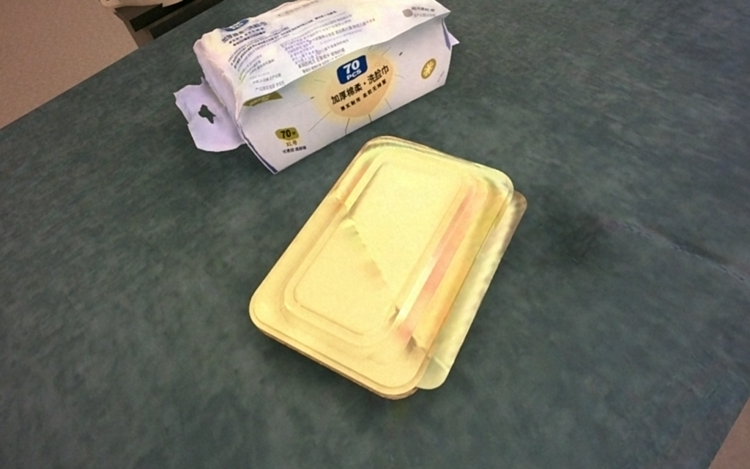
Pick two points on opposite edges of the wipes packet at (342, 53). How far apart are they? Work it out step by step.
Physical size ≈ 25.4 cm
Edge pixels: (189, 128), (442, 5)
Size in pixels = √((442 - 189)² + (128 - 5)²) = 281 px
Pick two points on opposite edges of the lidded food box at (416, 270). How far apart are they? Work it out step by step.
Physical size ≈ 14.2 cm
Edge pixels: (312, 215), (479, 304)
Size in pixels = √((479 - 312)² + (304 - 215)²) = 189 px
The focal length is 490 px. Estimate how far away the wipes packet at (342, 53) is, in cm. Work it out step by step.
Depth = focal length · physical size / size in pixels = 490 · 25.4 / 281 = 44.3 cm
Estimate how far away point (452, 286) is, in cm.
32.7
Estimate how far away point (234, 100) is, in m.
0.426
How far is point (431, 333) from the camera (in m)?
0.310
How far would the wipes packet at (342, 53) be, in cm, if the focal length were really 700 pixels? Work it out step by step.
Depth = focal length · physical size / size in pixels = 700 · 25.4 / 281 = 63.3 cm
